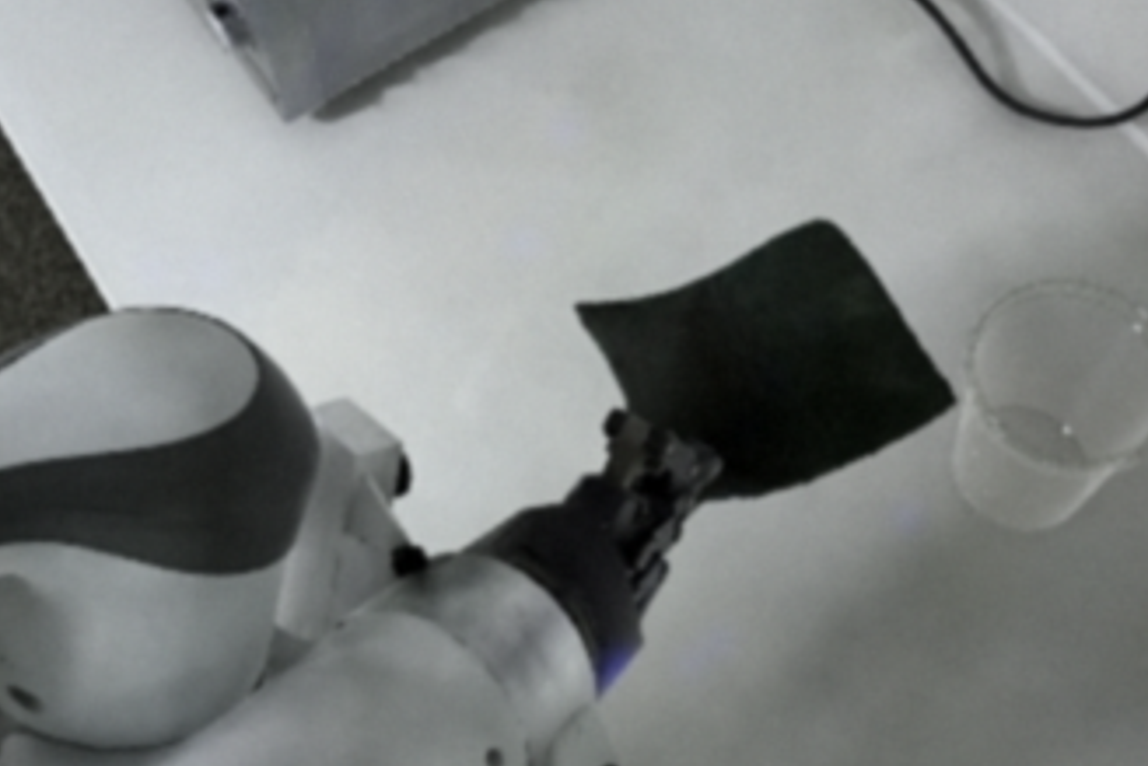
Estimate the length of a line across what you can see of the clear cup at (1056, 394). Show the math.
Actual span ≈ 10.8 cm
Edges: (1008, 287), (1097, 485)
Span in pixels = sqrt((1097 - 1008)^2 + (485 - 287)^2) = 217 px
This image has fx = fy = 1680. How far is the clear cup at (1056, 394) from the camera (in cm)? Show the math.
Distance from the camera = focal length * actual span / span in pixels = 1680 * 10.8 / 217 = 83.6 cm
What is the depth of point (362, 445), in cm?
61.0
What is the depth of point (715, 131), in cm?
104.6
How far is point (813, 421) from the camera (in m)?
0.755
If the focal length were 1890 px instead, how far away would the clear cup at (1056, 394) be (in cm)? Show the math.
Distance from the camera = focal length * actual span / span in pixels = 1890 * 10.8 / 217 = 94.1 cm
